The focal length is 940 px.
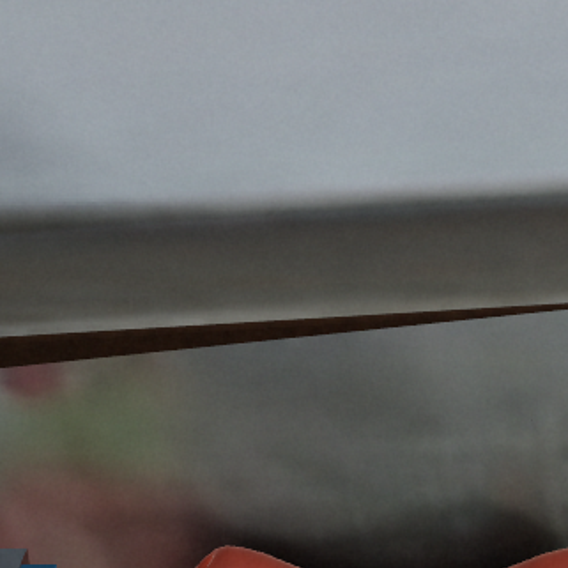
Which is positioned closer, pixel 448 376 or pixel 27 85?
pixel 27 85

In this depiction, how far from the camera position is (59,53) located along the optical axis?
8.4cm

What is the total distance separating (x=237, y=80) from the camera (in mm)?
94

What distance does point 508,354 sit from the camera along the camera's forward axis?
0.479ft

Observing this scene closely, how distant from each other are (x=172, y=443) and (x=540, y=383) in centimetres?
5.9

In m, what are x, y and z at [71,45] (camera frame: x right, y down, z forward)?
(-0.018, -0.020, 0.082)

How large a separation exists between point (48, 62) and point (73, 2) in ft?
0.05

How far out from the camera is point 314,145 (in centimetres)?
12.4

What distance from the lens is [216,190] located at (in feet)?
0.50

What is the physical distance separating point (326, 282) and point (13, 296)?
11.1cm

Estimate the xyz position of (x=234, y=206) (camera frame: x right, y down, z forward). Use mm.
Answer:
(-9, -13, 167)

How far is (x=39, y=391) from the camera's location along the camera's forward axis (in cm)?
14.6

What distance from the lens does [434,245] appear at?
24.6 cm

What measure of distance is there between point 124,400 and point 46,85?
65mm

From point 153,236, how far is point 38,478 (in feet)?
0.22

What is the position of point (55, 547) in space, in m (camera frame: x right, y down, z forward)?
(-0.037, 0.043, 0.150)

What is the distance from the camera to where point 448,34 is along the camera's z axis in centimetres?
8.4

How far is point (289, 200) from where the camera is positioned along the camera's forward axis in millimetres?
165

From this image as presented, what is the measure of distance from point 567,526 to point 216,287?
208 mm
